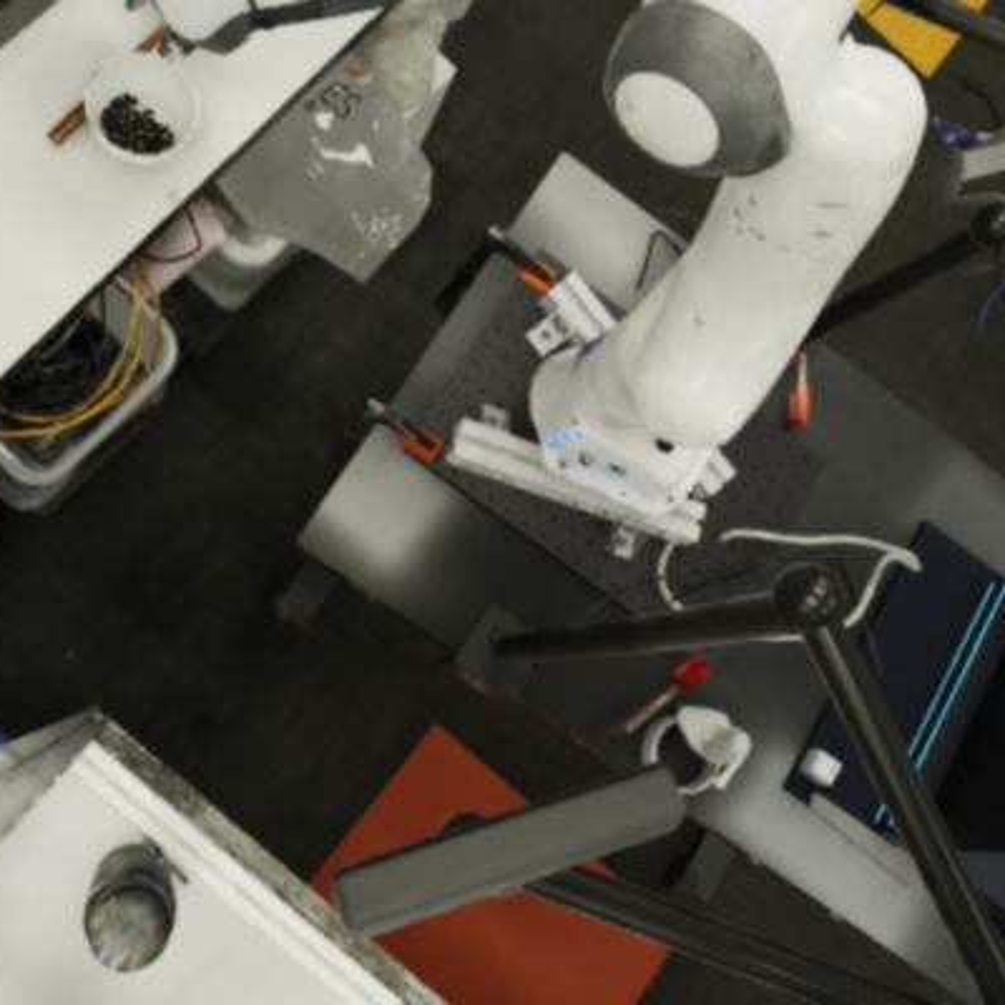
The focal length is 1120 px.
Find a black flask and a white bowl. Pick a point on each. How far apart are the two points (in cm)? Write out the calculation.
Black flask: pixel (136, 910), depth ≈ 97.8 cm
White bowl: pixel (149, 81), depth ≈ 120.4 cm
Difference across the image ≈ 80.8 cm
Depth difference = 120.4 − 97.8 = 22.6 cm
Distance = √(difference across the image² + depth difference²) = √(80.8² + 22.6²) = 83.9 cm
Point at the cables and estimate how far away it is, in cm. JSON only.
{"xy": [81, 393], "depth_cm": 141.9}
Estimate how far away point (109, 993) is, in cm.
117.9
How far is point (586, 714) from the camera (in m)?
1.294
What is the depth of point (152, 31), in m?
1.230
